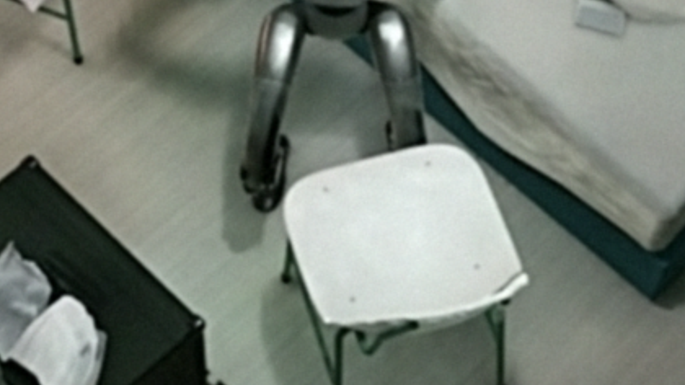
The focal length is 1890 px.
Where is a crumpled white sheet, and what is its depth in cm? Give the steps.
Position in the image: (79, 354)
Opposite edges: (38, 378), (97, 331)
Size in pixels = √((97 - 38)² + (378 - 331)²) = 75 px
Actual size ≈ 12.9 cm
Distance = focal length · actual size / size in pixels = 1890 · 12.9 / 75 = 325.1 cm
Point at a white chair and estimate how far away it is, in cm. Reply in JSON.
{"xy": [359, 242], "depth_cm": 393.8}
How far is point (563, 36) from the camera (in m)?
4.239
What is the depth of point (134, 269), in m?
3.416
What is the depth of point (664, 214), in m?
4.026
